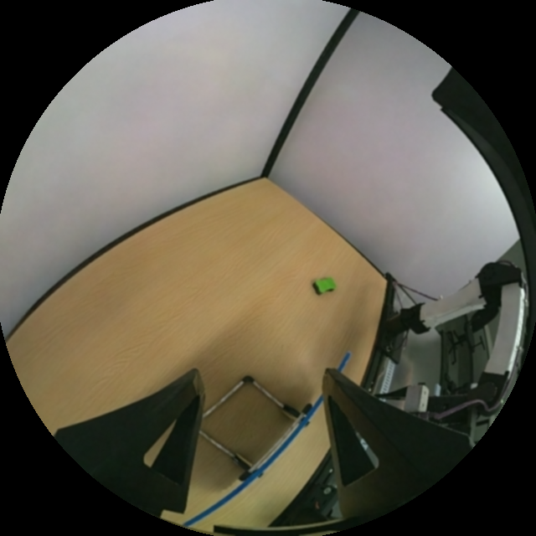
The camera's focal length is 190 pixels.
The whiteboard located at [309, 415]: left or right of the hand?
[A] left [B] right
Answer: [B]
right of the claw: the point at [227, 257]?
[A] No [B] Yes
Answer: [A]
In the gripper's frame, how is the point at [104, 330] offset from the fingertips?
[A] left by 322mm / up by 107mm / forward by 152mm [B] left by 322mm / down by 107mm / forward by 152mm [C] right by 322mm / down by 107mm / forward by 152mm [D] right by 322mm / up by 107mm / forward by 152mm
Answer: [B]
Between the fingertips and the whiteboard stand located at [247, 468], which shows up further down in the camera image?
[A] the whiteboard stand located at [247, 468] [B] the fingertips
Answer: [A]
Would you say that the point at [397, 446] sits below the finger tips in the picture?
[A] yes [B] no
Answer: [A]
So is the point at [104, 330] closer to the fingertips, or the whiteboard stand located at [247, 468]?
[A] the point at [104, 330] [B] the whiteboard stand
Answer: [B]
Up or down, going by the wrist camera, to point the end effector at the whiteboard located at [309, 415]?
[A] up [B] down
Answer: [B]
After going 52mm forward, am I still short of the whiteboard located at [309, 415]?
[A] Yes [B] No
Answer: [B]
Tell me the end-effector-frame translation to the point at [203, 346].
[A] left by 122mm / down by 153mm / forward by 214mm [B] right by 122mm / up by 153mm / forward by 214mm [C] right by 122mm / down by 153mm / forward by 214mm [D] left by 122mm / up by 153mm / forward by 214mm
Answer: [A]
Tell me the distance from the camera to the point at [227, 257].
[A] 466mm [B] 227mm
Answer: [A]
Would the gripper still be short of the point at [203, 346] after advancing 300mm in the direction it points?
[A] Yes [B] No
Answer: [B]
